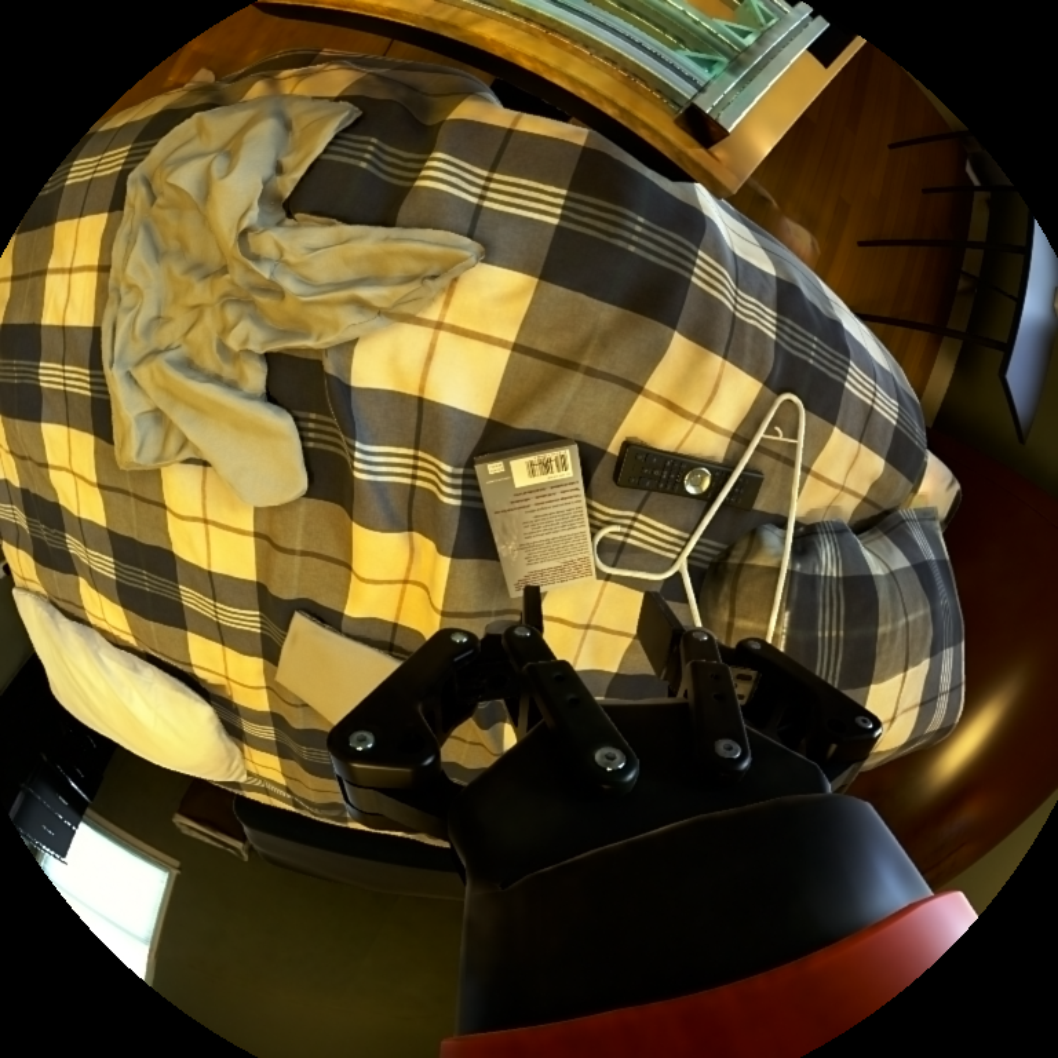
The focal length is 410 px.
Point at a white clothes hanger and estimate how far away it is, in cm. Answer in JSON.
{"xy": [682, 562], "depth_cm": 44.6}
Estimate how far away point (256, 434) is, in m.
0.37
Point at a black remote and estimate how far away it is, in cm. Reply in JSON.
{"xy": [650, 460], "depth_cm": 41.6}
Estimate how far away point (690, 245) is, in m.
0.33
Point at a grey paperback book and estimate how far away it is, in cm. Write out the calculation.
Position in the image: (540, 513)
Endpoints: (492, 527), (586, 508)
Apparent size = √((586 − 492)² + (527 − 508)²) = 96 px
True size ≈ 10.3 cm
Depth = focal length × true size / apparent size = 410 × 10.3 / 96 = 44.0 cm
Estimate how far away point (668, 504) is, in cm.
47.4
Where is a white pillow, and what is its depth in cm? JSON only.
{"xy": [142, 710], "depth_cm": 48.0}
